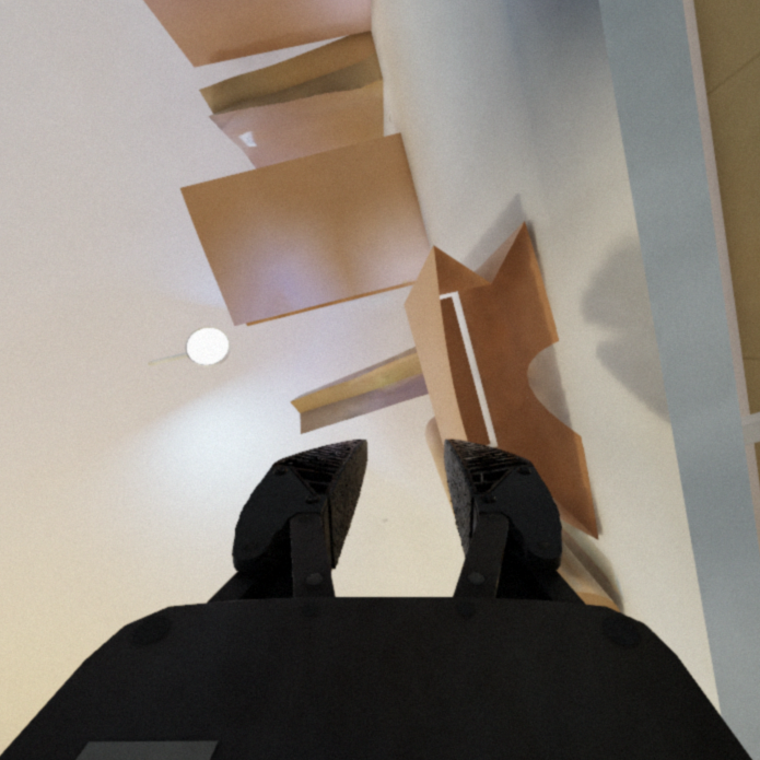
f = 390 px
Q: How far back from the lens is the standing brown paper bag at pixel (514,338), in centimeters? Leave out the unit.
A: 32.4
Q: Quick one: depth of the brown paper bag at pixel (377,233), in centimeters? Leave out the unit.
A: 59.8
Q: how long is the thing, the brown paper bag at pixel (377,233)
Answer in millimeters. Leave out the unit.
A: 331
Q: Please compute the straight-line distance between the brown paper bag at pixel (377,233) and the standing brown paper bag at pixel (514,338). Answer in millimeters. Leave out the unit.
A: 369
